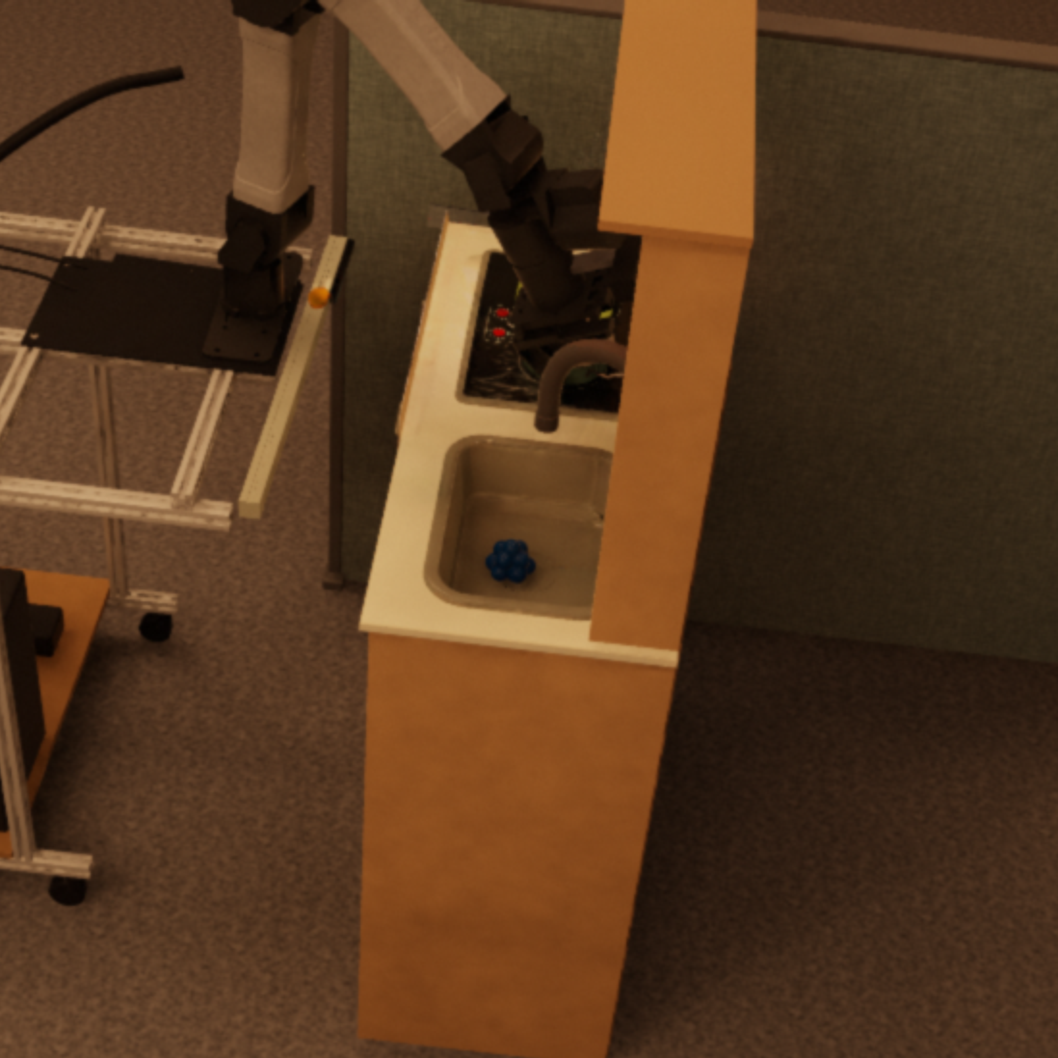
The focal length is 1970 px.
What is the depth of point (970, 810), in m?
2.499
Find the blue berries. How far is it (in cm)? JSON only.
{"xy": [509, 567], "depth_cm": 185.9}
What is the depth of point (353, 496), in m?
2.595
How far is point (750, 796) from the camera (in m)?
2.482
